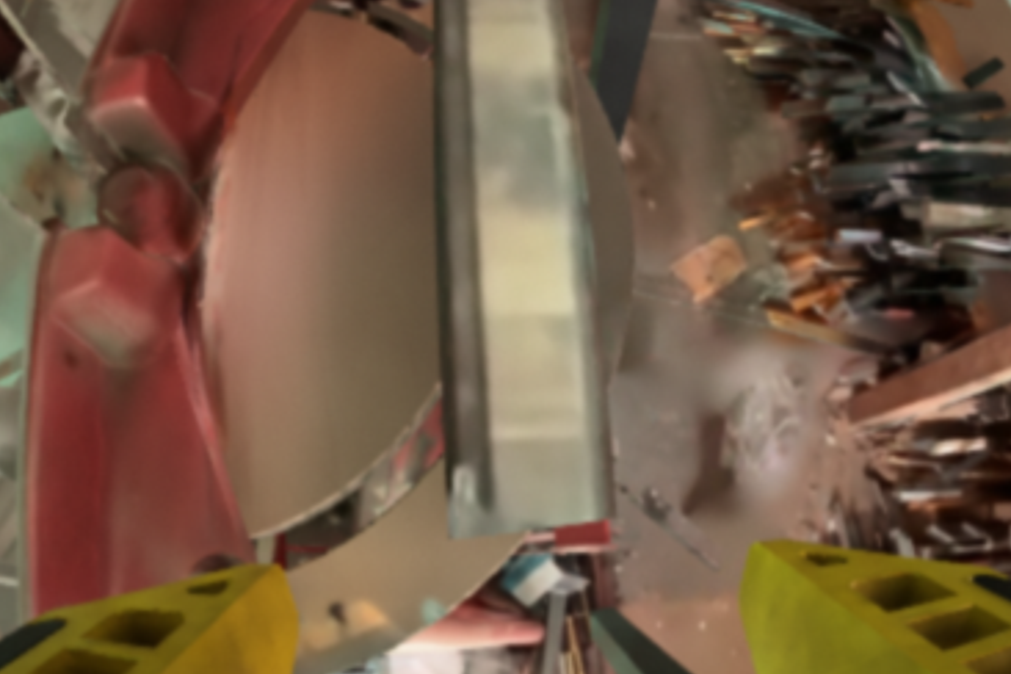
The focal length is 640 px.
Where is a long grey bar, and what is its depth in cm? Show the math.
Pixel: (553, 357)
Opposite edges: (433, 187), (585, 178)
Span in pixels = √((585 - 433)² + (187 - 178)²) = 152 px
Real span ≈ 3.5 cm
Distance from the camera = focal length × real span / span in pixels = 640 × 3.5 / 152 = 14.7 cm
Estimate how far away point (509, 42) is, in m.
0.15
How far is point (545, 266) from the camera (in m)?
0.14
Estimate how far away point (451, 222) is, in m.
0.14
